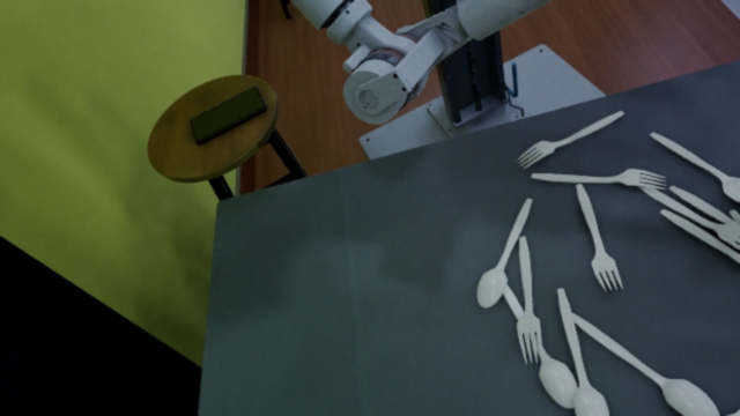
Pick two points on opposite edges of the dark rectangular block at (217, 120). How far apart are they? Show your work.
True size ≈ 16.8 cm
Opposite edges: (192, 134), (263, 97)
Apparent size = sqrt((263 - 192)^2 + (134 - 97)^2) = 80 px
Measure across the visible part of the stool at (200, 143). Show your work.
True size ≈ 28.6 cm
Opposite edges: (149, 158), (276, 123)
Apparent size = sqrt((276 - 149)^2 + (158 - 123)^2) = 132 px
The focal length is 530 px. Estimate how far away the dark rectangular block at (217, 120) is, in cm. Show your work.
Distance from the camera = focal length * true size / apparent size = 530 * 16.8 / 80 = 111.3 cm
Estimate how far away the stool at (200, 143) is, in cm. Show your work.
Distance from the camera = focal length * true size / apparent size = 530 * 28.6 / 132 = 114.8 cm
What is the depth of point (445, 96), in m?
1.205
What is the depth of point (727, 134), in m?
0.703
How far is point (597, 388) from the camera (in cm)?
56.8
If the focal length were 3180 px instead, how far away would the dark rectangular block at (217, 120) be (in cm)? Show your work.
Distance from the camera = focal length * true size / apparent size = 3180 * 16.8 / 80 = 667.8 cm
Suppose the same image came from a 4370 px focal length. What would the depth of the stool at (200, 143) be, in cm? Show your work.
Distance from the camera = focal length * true size / apparent size = 4370 * 28.6 / 132 = 946.8 cm
